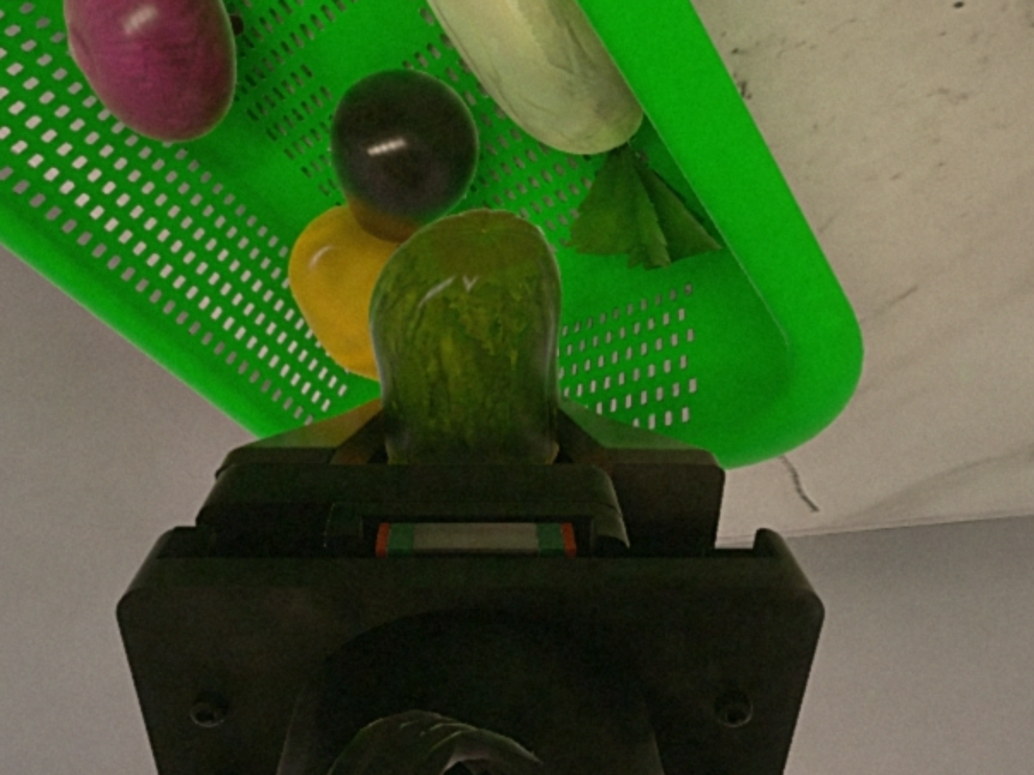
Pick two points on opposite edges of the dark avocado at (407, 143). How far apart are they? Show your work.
Real span ≈ 5.8 cm
Opposite edges: (339, 189), (466, 104)
Apparent span = √((466 - 339)² + (189 - 104)²) = 153 px
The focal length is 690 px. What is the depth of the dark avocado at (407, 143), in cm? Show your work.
Distance = focal length × real span / apparent span = 690 × 5.8 / 153 = 26.2 cm
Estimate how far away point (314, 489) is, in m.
0.115
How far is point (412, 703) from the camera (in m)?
0.086
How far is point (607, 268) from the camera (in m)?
0.328
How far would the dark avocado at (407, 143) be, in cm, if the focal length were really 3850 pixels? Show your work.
Distance = focal length × real span / apparent span = 3850 × 5.8 / 153 = 145.9 cm
